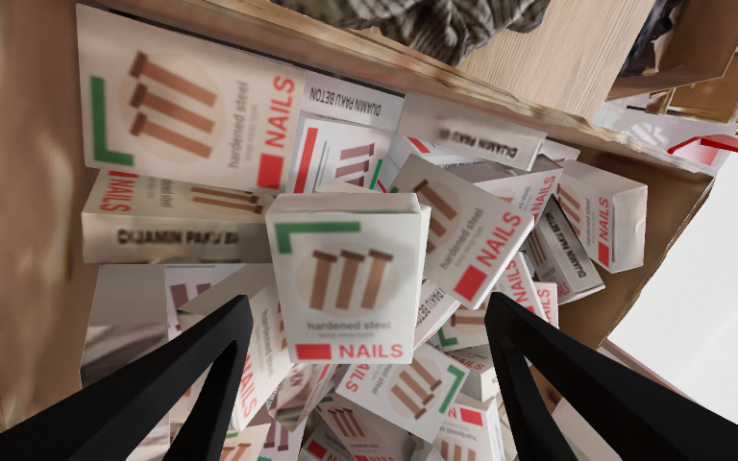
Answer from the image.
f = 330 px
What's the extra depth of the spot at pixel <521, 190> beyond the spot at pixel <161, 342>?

Approximately 0.142 m

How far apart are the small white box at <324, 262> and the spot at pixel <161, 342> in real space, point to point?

Approximately 0.069 m

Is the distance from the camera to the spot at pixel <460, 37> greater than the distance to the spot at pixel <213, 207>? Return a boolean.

True

